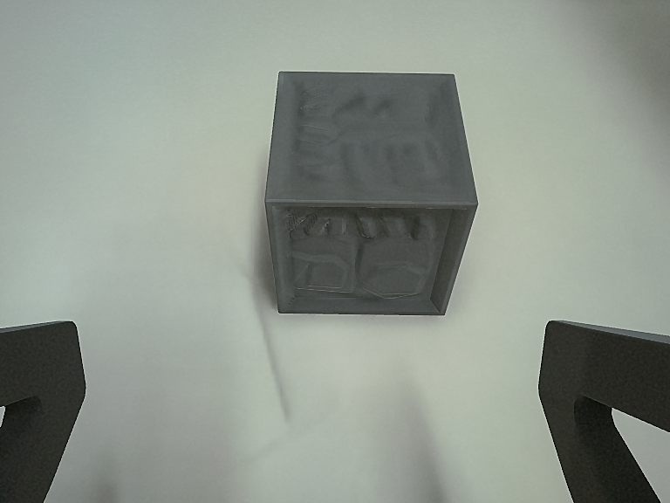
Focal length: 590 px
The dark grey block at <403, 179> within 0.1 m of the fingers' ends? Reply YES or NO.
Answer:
YES.
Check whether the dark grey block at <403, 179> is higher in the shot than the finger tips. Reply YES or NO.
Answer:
YES.
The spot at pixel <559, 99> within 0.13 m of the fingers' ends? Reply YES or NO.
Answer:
NO.
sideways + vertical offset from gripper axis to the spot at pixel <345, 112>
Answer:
Right 0.007 m / up 0.033 m.
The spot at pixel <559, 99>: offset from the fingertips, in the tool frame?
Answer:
Right 0.101 m / up 0.028 m / forward 0.173 m.
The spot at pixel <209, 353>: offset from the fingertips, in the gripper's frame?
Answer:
Left 0.034 m / down 0.038 m / forward 0.069 m.
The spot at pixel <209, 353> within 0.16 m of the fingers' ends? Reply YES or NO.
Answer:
YES.
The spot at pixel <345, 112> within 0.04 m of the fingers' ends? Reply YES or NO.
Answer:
NO.
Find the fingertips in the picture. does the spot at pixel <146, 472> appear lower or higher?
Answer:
Lower.
